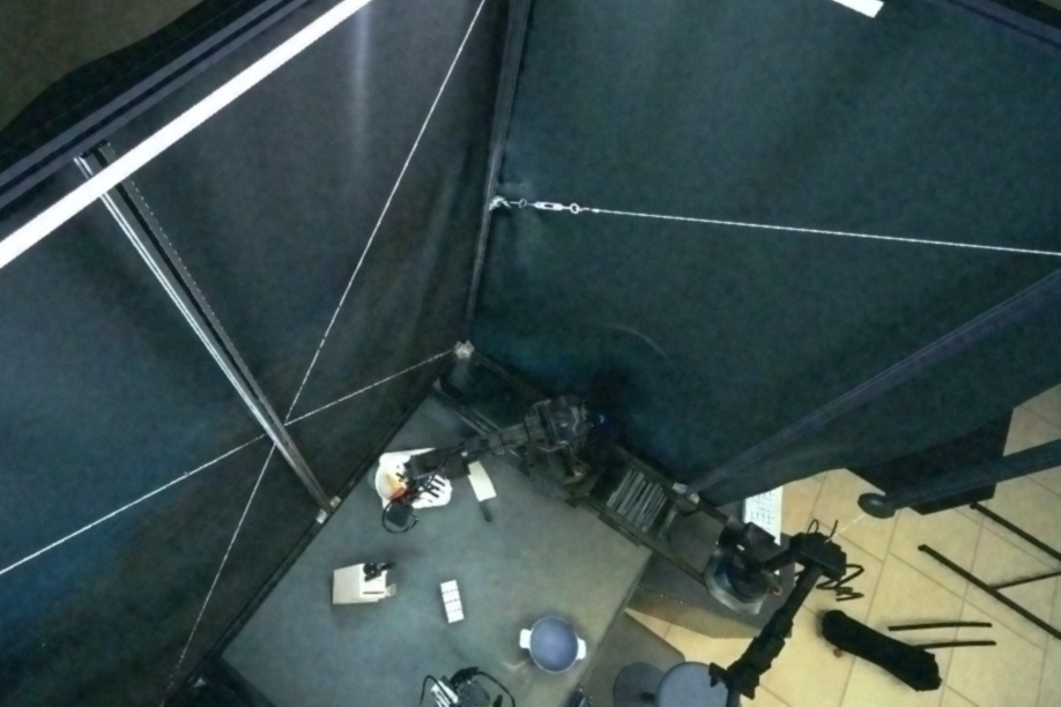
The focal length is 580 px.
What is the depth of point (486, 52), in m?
0.859
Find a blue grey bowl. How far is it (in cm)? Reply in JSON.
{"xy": [549, 632], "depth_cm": 141.9}
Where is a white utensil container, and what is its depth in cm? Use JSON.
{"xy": [349, 586], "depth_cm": 134.7}
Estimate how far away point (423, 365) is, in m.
1.548
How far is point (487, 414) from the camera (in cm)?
167.2
